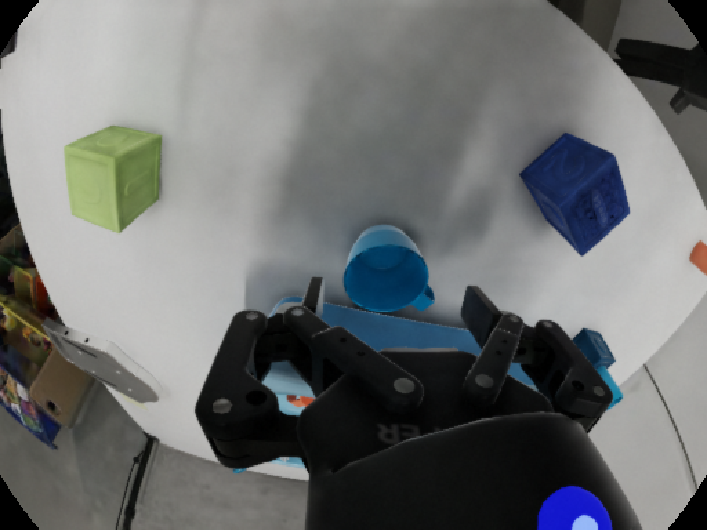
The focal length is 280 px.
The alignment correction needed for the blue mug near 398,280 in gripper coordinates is 9 mm right and 12 mm down.
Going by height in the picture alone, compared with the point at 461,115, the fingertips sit lower.
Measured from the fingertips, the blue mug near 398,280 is 38 mm away.
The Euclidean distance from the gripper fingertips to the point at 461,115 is 118 mm.
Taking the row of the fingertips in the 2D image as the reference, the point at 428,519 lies below it.
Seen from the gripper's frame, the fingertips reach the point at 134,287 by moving 263 mm left, 37 mm down and 64 mm forward.
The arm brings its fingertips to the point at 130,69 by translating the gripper 182 mm left, 160 mm up and 9 mm forward.
